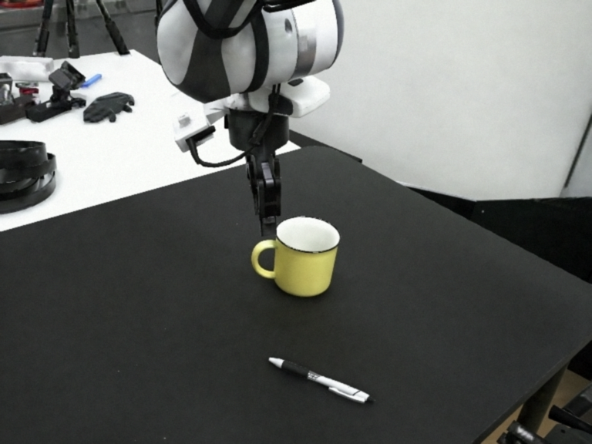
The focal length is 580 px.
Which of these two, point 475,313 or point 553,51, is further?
point 553,51

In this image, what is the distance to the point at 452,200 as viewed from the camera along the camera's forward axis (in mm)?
1633

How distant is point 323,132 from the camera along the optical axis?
2193 millimetres

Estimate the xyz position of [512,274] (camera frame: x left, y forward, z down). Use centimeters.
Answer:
(-35.5, 95.4, 8.6)

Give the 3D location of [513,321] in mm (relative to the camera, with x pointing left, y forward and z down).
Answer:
(-317, 850, 145)

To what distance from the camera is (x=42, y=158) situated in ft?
3.40

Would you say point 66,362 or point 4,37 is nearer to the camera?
point 66,362

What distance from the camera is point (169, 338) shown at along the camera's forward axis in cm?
75.0

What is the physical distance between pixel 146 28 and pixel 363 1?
93.9 cm

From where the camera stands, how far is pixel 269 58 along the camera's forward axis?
0.53 meters

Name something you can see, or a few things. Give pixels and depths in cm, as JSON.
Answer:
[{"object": "yellow mug", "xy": [306, 243], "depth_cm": 89.4}, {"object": "coiled black strip", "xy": [21, 153], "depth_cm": 98.8}]

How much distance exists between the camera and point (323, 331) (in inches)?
31.14

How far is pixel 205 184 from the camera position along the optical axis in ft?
3.64

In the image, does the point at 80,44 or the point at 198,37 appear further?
the point at 80,44

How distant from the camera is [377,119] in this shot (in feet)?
6.66

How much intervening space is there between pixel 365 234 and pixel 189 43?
0.59 metres

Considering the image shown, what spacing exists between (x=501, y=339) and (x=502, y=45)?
114.0cm

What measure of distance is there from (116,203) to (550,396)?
2.725ft
